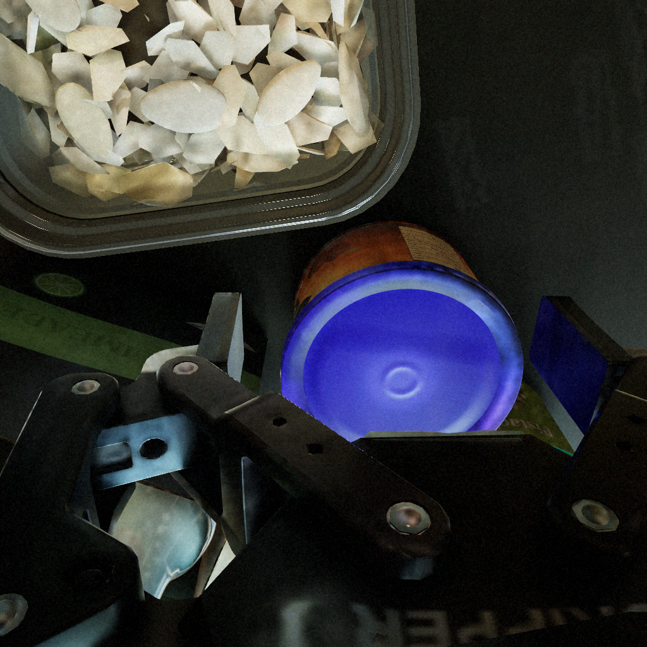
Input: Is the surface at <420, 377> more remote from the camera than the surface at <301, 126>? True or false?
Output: true
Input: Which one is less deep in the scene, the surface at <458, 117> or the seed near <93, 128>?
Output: the seed near <93, 128>
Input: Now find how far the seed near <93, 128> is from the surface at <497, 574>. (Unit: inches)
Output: 6.9 inches
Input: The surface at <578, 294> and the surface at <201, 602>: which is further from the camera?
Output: the surface at <578, 294>
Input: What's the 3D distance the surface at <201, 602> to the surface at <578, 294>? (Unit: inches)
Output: 9.3 inches
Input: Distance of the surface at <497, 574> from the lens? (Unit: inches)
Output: 2.9 inches
